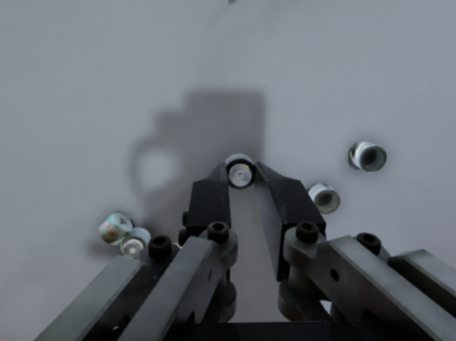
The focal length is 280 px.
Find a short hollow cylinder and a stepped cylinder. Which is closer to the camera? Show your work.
Short hollow cylinder: pixel (374, 160), depth ≈ 15.4 cm
Stepped cylinder: pixel (239, 167), depth ≈ 12.3 cm
Depths: 12.3 < 15.4
Answer: stepped cylinder
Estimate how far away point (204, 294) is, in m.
0.05
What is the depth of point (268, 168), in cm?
11.9
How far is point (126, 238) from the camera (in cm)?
15.4
